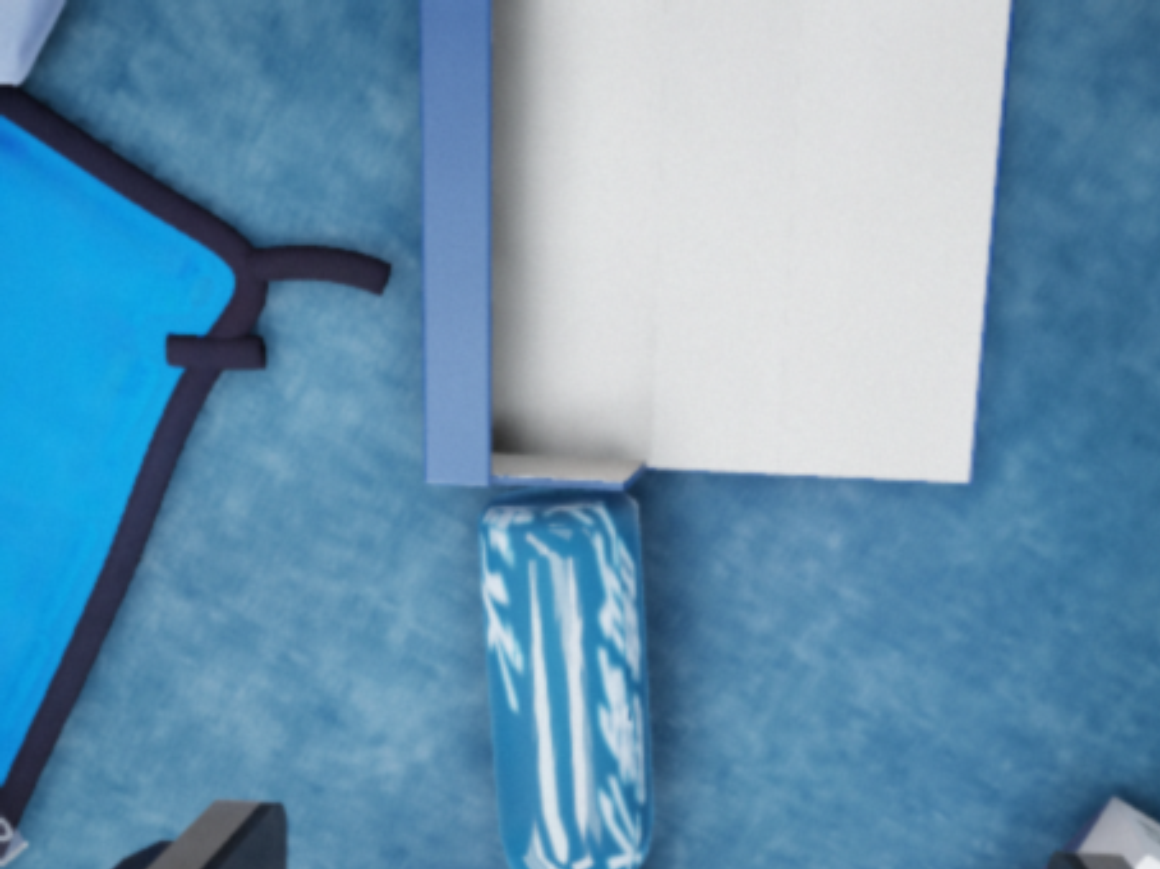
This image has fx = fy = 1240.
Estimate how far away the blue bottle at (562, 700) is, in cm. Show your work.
Physical size ~ 4.1 cm
Edges: (490, 705), (648, 695)
Apparent size = sqrt((648 - 490)**2 + (705 - 695)**2) = 158 px
Distance = focal length * physical size / apparent size = 1240 * 4.1 / 158 = 32.2 cm
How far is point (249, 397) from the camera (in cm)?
34.6
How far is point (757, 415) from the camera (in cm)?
33.1
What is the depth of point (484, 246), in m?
0.297
